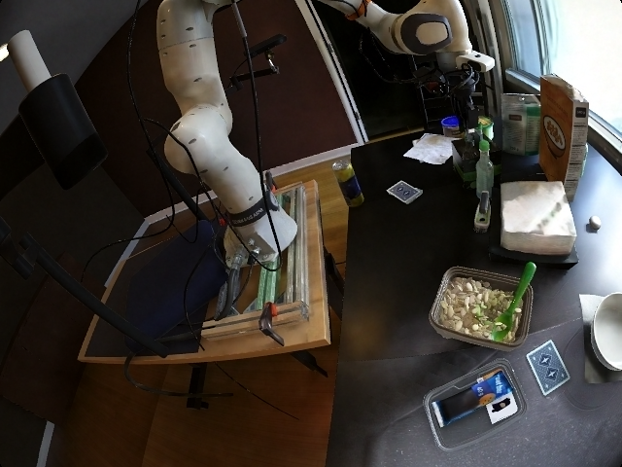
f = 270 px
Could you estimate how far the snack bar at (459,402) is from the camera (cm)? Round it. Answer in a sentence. The snack bar at (459,402) appears at a camera distance of 33 cm.
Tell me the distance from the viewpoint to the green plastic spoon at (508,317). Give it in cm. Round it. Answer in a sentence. The camera's distance to the green plastic spoon at (508,317) comes out to 36 cm.
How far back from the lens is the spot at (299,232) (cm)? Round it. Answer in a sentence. The spot at (299,232) appears at a camera distance of 70 cm.
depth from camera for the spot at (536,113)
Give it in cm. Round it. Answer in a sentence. The camera sees the spot at (536,113) at a depth of 53 cm.
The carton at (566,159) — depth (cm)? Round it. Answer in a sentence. The carton at (566,159) appears at a camera distance of 41 cm.
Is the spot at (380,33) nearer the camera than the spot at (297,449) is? Yep
